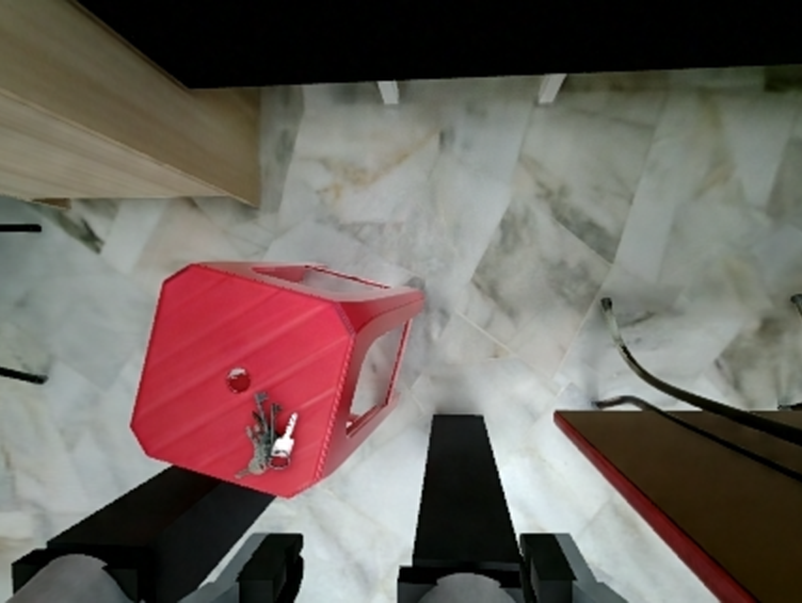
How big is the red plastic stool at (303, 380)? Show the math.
Real size ≈ 46.3 cm
Edge pixels: (149, 341), (397, 405)
Size in pixels = √((397 − 149)² + (405 − 341)²) = 256 px
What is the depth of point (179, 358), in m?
0.40
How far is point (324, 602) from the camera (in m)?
0.86
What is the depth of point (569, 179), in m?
0.80
